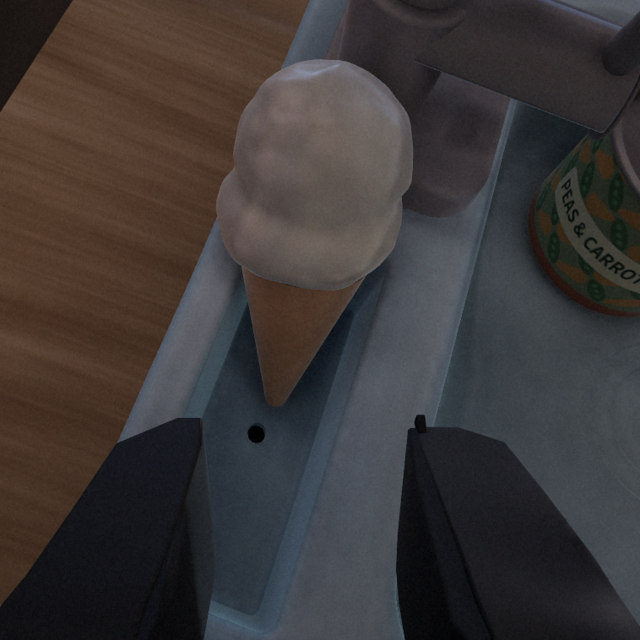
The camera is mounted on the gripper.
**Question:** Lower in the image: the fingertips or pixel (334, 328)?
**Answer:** The fingertips are lower in the image.

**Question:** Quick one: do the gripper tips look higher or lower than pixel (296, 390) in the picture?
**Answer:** The gripper tips are lower in the picture.

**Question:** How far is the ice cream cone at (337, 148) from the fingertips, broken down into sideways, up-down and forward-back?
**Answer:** That's 6 millimeters right, 35 millimeters up and 53 millimeters forward.

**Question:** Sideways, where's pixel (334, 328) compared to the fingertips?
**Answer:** About 10 millimeters right, I think.

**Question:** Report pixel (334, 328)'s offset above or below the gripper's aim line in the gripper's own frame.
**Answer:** In the gripper's own frame, the vertical correction needed to align with pixel (334, 328) is 34 millimeters down.

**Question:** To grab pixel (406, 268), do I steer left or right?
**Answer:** Right, I think.

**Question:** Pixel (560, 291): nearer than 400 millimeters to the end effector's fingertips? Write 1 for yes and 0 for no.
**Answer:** 1

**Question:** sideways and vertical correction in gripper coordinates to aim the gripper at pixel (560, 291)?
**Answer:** To line the gripper up with pixel (560, 291) in its own frame, it should move 92 millimeters right and 41 millimeters down.

